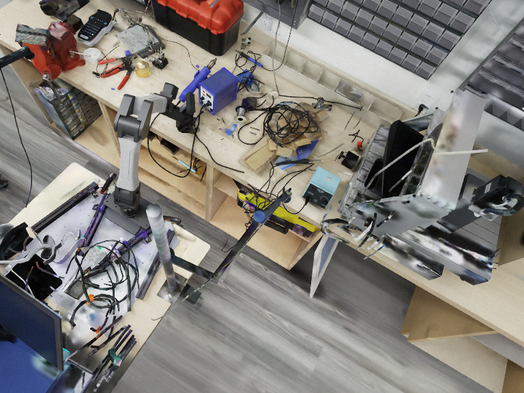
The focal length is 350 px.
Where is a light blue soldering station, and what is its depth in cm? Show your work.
Location: (324, 184)
Endpoints: (313, 203), (330, 172)
Size in the image = √((330 - 313)² + (203 - 172)²) = 35 px
Physical size ≈ 14.7 cm
Depth = focal length · physical size / size in the image = 350 · 14.7 / 35 = 147.0 cm
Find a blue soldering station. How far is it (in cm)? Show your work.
Location: (209, 95)
Endpoints: (199, 103), (235, 76)
Size in the image = √((235 - 199)² + (103 - 76)²) = 45 px
Physical size ≈ 20.9 cm
Depth = focal length · physical size / size in the image = 350 · 20.9 / 45 = 162.6 cm
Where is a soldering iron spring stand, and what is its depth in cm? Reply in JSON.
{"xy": [160, 64], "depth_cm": 168.1}
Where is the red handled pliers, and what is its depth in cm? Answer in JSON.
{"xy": [126, 67], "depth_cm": 165.6}
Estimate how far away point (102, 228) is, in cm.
134.0
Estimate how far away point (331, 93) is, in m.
1.72
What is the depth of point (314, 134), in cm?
164.2
